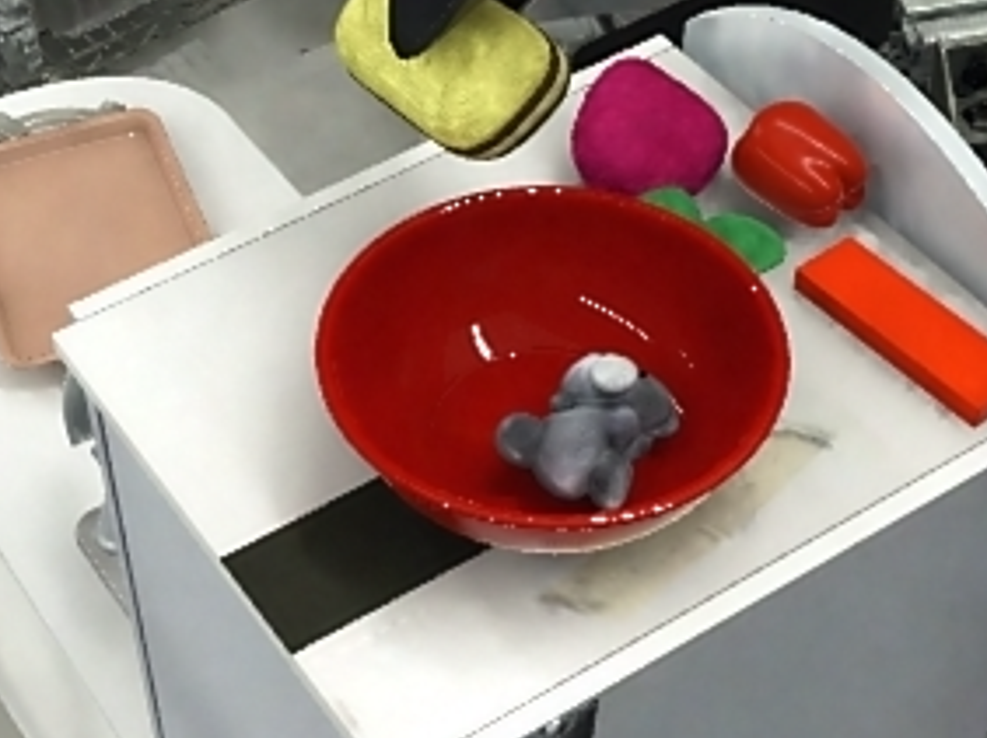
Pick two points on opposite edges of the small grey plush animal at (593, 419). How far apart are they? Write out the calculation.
Actual size ≈ 5.2 cm
Opposite edges: (543, 489), (633, 365)
Size in pixels = √((633 − 543)² + (489 − 365)²) = 153 px
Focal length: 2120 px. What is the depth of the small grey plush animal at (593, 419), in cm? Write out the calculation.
Distance from the camera = focal length × actual size / size in pixels = 2120 × 5.2 / 153 = 72.1 cm
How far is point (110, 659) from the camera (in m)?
1.158
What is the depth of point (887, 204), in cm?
82.4
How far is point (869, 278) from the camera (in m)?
0.788
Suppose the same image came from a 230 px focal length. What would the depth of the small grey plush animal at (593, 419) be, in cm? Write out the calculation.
Distance from the camera = focal length × actual size / size in pixels = 230 × 5.2 / 153 = 7.8 cm
